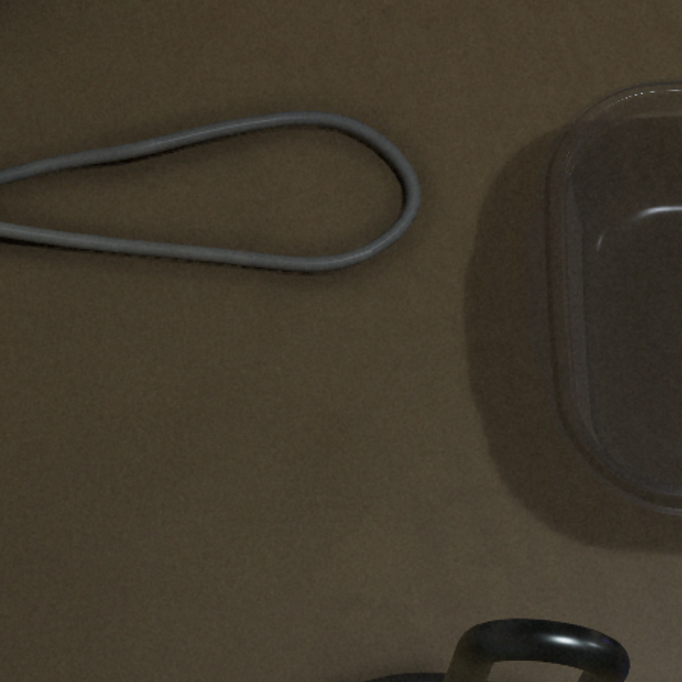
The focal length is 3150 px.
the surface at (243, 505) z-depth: 1033mm
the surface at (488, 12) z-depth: 1096mm
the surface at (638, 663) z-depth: 1024mm
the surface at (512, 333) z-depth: 1058mm
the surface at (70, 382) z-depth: 1044mm
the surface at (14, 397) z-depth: 1041mm
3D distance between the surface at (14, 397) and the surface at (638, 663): 222mm
